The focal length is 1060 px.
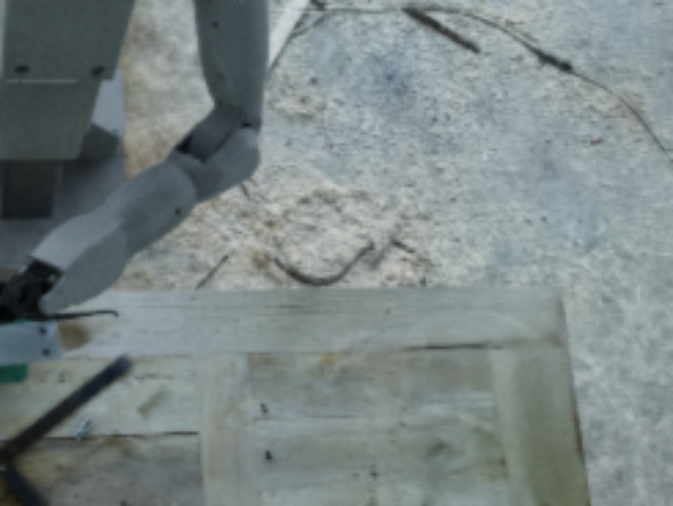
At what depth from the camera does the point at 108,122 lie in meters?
2.45

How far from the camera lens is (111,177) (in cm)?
255.5

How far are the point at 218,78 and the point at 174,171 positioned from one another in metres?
0.17

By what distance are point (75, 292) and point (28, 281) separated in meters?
0.07

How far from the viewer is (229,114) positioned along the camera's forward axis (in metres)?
1.73

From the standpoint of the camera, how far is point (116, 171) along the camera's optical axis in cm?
256.4

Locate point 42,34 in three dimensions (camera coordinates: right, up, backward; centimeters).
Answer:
(-42.5, 32.2, -151.8)

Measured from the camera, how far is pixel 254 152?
174.4cm

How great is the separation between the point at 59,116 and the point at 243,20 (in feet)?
1.66

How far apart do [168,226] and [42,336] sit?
0.29m

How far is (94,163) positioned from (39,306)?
1125 millimetres

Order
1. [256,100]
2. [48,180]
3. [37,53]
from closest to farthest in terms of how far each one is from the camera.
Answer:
[37,53], [256,100], [48,180]

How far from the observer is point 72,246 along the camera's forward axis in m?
1.52

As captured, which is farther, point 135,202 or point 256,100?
point 256,100

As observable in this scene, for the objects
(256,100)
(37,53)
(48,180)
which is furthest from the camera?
(48,180)

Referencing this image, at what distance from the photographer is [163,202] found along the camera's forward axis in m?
1.62

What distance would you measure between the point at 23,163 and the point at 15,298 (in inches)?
29.06

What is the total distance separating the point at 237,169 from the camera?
67.81 inches

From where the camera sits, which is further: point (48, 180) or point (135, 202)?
point (48, 180)

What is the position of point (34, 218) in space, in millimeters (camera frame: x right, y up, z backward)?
(-714, 86, -2459)

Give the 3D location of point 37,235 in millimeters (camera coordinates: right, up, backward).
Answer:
(-704, 47, -2447)

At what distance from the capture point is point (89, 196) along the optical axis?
2520 mm
